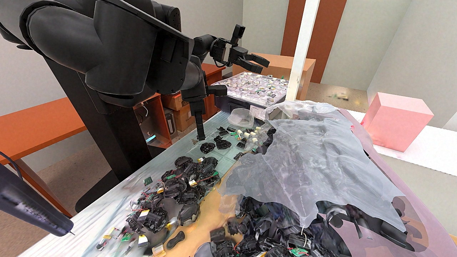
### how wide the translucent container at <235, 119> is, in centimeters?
11 cm

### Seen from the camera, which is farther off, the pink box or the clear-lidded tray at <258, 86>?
It's the clear-lidded tray.

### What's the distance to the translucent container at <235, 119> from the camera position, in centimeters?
I'd estimate 79 cm.

